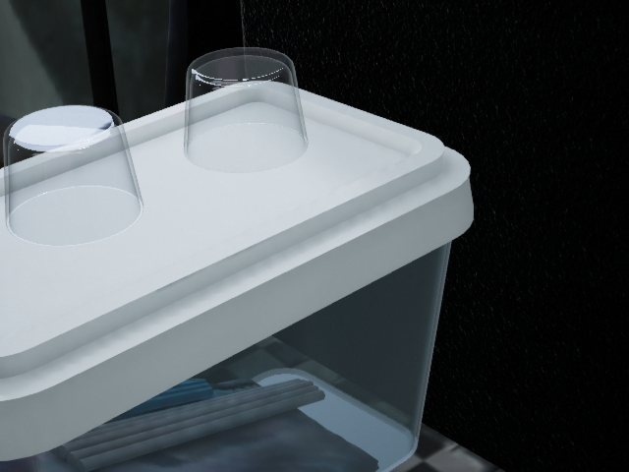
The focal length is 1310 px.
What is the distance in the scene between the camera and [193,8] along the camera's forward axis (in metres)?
1.21

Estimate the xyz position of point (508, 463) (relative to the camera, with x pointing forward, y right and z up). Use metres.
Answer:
(1.018, 0.150, -0.176)

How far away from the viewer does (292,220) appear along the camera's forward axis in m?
0.73

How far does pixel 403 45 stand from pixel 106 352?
398 mm

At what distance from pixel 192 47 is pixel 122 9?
1053 millimetres

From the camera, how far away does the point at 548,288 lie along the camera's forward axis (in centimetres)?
91.8

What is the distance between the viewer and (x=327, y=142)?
84.3cm

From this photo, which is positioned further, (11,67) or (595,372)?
(11,67)

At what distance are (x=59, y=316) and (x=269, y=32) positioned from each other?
1.549 feet

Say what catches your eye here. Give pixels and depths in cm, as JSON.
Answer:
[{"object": "upturned clear cup", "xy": [230, 132], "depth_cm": 79.7}]

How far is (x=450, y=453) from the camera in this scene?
3.014ft

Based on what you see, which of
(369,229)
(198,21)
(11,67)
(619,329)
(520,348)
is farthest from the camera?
(11,67)

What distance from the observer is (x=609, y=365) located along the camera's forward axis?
2.948ft

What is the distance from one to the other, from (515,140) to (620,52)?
4.54 inches

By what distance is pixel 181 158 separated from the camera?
2.723ft

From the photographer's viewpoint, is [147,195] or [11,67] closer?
[147,195]

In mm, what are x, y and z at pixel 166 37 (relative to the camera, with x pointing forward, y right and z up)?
(2168, -244, 327)

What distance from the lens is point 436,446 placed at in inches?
36.47
